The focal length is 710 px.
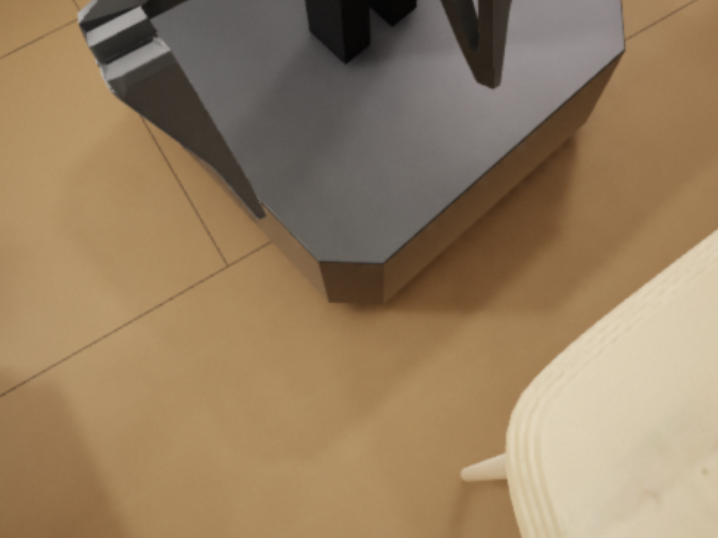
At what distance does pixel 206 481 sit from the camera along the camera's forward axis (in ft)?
3.63

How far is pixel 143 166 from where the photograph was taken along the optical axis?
1.28 meters

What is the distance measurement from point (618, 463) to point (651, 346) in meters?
0.07

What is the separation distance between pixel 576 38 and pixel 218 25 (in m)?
0.53

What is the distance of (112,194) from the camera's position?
4.143 feet

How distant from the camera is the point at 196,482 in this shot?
1107mm

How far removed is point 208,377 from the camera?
1.16 metres

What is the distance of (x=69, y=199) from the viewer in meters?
1.26

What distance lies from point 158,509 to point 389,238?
55.8 centimetres

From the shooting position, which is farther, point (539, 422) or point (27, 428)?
point (27, 428)

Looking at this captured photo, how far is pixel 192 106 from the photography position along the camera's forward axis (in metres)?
0.21

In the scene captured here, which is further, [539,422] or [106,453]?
[106,453]

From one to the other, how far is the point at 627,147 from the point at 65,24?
1.08 m

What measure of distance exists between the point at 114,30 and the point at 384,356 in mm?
974

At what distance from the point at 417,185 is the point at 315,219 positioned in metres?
0.15

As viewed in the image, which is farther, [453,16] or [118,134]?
[118,134]

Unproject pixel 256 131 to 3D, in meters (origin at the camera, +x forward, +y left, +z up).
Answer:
(1.016, 0.146, 0.196)

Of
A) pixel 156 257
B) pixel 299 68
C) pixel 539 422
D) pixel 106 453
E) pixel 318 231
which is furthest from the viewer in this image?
pixel 156 257

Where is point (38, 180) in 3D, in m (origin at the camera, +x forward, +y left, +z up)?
(1.276, 0.574, 0.160)

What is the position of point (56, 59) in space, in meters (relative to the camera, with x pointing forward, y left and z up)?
(1.353, 0.574, 0.398)

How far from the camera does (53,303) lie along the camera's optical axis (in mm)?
1204

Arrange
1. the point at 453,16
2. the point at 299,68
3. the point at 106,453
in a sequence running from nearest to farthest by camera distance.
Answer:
the point at 453,16
the point at 299,68
the point at 106,453

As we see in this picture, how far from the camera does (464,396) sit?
1136 mm
